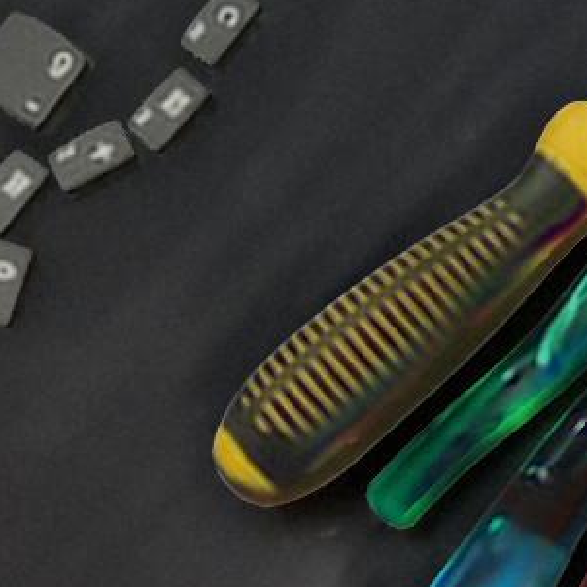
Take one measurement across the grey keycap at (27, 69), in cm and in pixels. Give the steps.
True size: about 1.5 cm
Edge pixels: (0, 106), (56, 31)
Apparent size = sqrt((56 - 0)^2 + (106 - 31)^2) = 94 px
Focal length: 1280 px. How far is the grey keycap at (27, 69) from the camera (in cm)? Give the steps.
Depth = focal length * true size / apparent size = 1280 * 1.5 / 94 = 20.4 cm
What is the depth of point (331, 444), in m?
0.181
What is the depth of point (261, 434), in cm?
18.0
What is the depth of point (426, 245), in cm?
18.5
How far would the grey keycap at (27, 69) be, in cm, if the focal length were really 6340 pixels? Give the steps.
Depth = focal length * true size / apparent size = 6340 * 1.5 / 94 = 101.2 cm
